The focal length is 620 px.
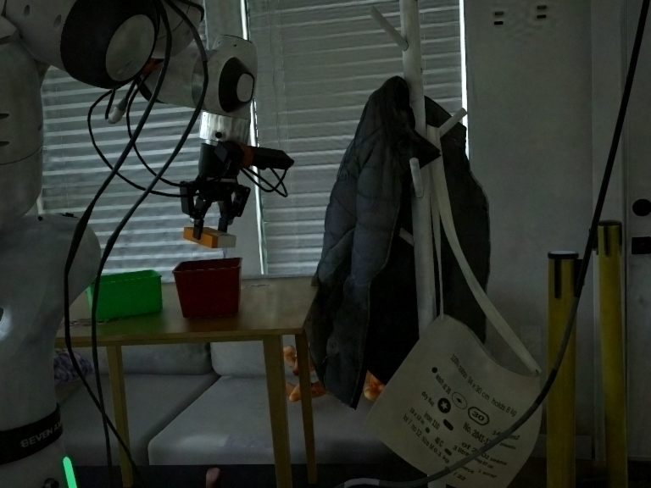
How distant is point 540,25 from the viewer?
2225mm

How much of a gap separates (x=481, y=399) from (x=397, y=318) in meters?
0.42

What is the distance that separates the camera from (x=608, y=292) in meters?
1.95

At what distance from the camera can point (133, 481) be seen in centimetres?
164.4

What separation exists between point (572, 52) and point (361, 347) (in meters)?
1.54

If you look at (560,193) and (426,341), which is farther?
(560,193)

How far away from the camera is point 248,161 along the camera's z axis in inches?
40.31

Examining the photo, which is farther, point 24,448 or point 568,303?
point 568,303

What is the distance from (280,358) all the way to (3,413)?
496 mm

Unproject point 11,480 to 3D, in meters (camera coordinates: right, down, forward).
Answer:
(-0.361, 0.273, 0.708)

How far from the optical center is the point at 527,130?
7.500 feet

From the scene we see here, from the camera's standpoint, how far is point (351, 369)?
1.30m

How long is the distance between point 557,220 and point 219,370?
4.641 ft

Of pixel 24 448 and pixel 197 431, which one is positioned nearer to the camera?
pixel 24 448

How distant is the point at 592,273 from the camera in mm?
2308

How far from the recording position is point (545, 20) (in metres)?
2.22

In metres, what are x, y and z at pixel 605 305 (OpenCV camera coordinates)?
(0.894, 0.196, 1.966)
